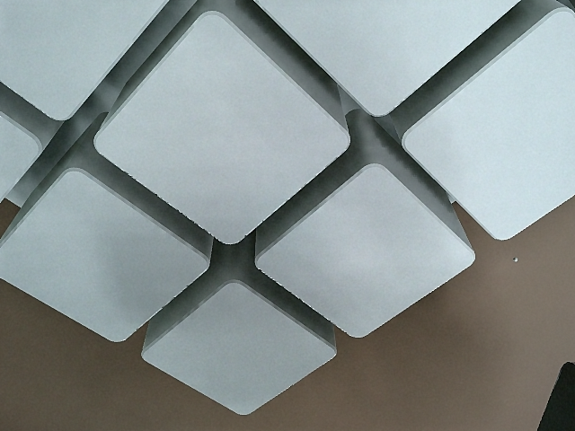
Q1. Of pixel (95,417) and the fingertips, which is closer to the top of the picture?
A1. the fingertips

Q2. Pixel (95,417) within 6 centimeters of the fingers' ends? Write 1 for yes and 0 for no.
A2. 0

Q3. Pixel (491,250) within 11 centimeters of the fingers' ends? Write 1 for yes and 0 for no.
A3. 1

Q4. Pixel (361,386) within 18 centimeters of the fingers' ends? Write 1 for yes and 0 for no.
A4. 1

